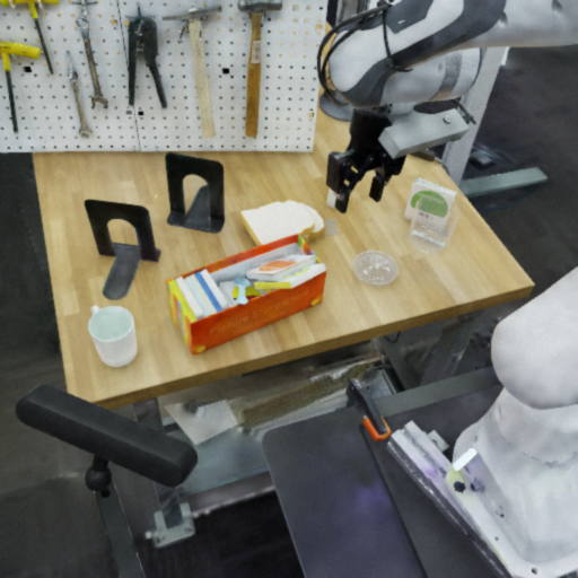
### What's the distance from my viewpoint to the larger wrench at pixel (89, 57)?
Around 1216mm

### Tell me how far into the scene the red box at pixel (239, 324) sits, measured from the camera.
Around 1079mm

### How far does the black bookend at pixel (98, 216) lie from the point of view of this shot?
Around 1128mm

